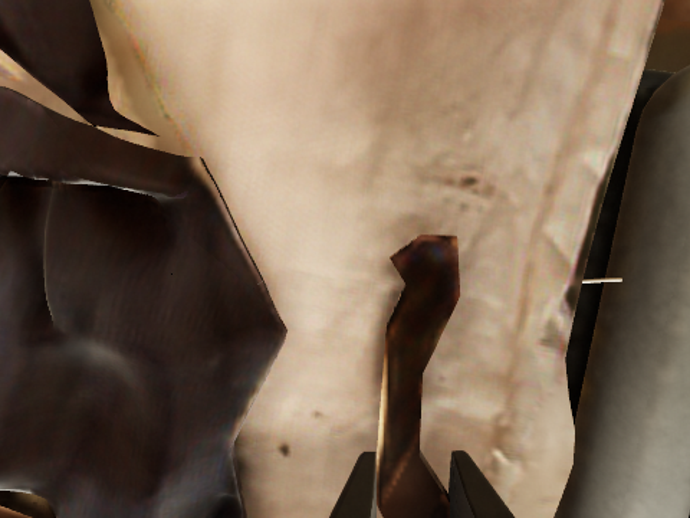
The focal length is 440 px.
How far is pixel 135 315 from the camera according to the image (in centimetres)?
9.5

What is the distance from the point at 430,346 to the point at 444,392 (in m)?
0.02

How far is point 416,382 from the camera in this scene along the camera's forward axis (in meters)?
0.09

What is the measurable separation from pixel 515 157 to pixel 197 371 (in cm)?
8.5

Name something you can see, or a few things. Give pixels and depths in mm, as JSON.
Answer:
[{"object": "dark brown spanner", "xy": [420, 317], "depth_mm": 88}]

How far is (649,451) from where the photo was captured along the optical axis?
0.701ft

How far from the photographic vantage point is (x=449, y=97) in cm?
9.6

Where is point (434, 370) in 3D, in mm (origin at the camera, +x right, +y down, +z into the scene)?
(22, 27, 105)

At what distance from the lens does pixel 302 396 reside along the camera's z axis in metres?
0.11

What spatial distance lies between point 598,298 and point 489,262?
0.749 ft

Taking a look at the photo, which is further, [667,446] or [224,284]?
[667,446]

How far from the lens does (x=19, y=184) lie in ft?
0.34

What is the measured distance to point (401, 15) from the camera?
0.313ft

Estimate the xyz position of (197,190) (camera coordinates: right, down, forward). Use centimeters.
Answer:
(-3.2, -1.5, 10.1)

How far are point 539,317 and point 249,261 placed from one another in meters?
0.07

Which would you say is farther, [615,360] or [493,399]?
[615,360]

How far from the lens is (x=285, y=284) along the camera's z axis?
0.351ft
